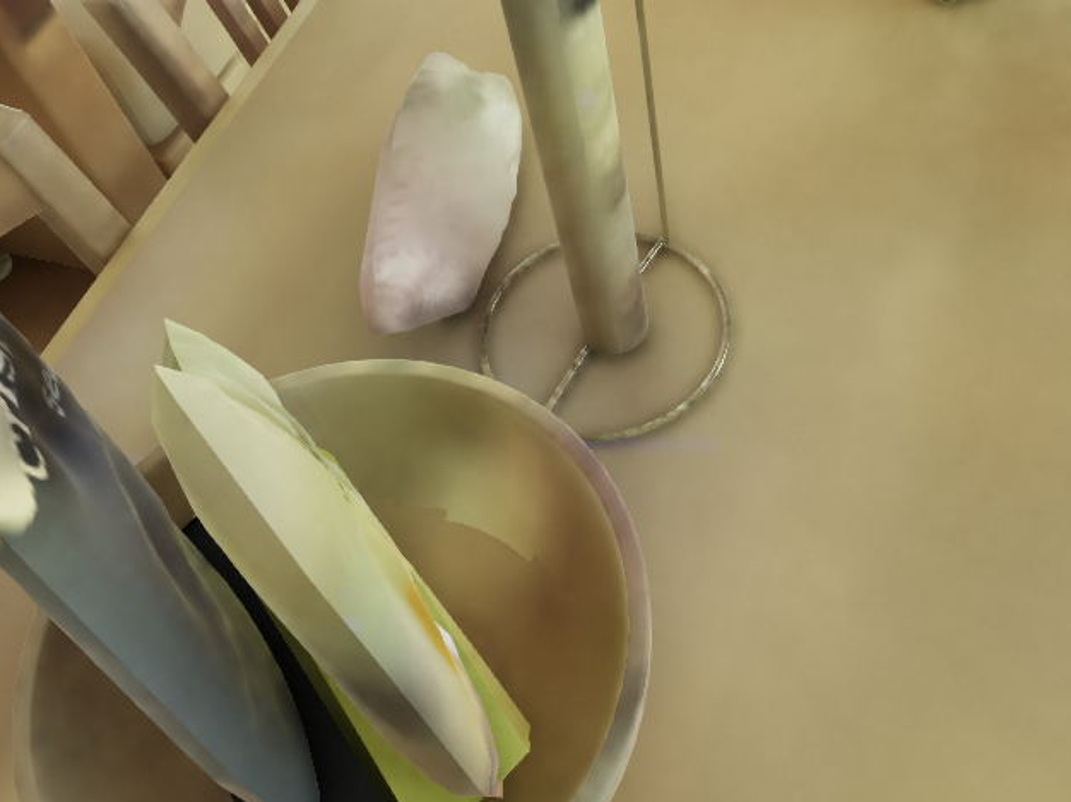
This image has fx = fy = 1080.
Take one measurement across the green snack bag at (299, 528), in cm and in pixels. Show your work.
Real size: about 20.6 cm
Edge pixels: (164, 333), (485, 796)
Apparent size = sqrt((485 - 164)^2 + (796 - 333)^2) = 563 px
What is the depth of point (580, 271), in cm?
59.7
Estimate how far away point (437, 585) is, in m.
0.589
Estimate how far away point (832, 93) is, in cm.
76.6
